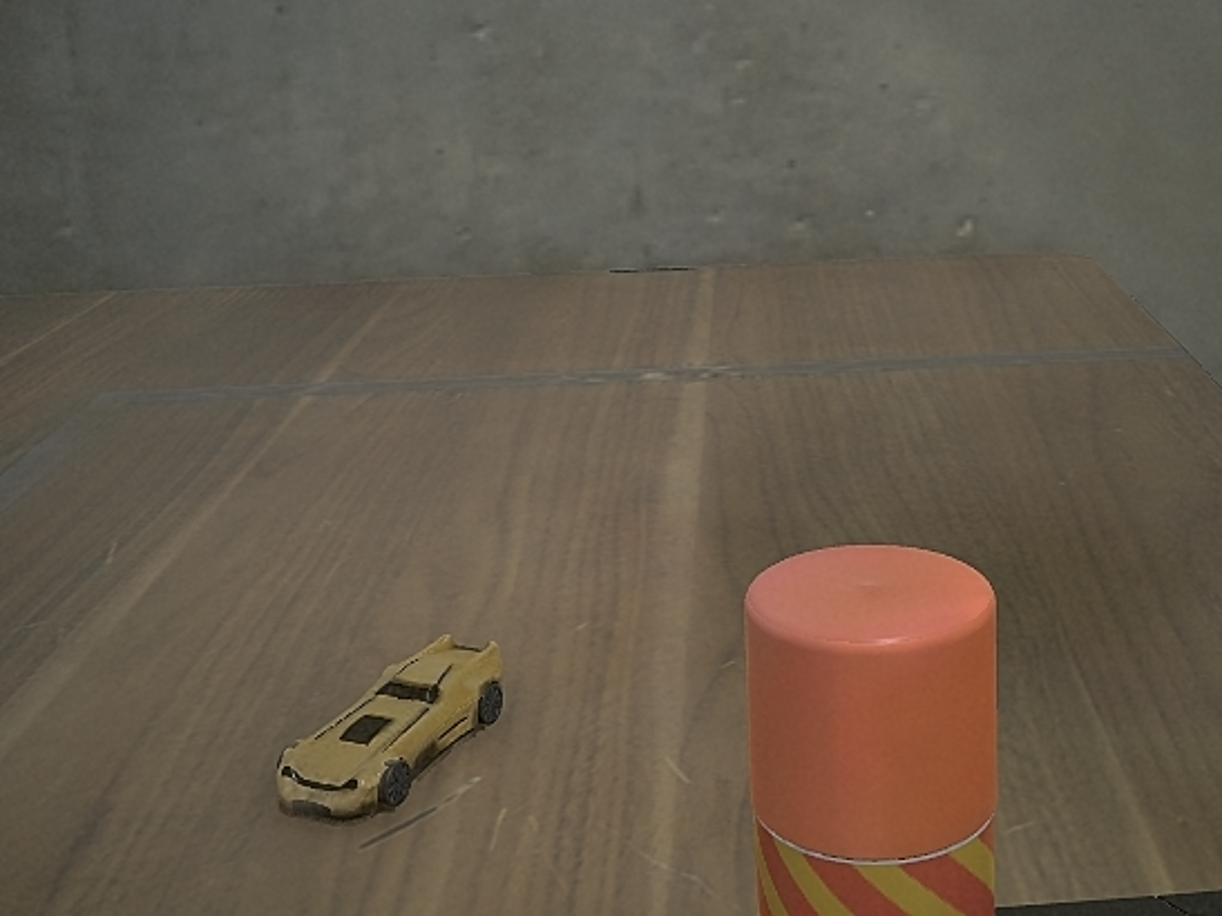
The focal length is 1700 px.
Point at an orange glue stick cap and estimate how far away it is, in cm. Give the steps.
Pixel: (823, 687)
Opposite edges: (870, 545), (870, 860)
Size in the image = 860 - 545 = 315 px
Physical size: about 3.5 cm
Distance from the camera = focal length * physical size / size in the image = 1700 * 3.5 / 315 = 18.9 cm
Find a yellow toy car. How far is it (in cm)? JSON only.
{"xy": [463, 691], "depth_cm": 43.3}
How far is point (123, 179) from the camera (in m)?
0.978
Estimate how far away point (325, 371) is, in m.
0.790
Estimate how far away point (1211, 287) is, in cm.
97.7
